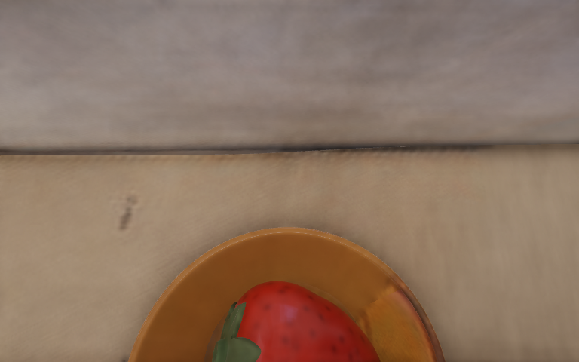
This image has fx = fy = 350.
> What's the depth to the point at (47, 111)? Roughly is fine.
Around 4 inches
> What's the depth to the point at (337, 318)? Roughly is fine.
Around 3 inches
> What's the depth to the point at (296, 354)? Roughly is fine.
Around 3 inches
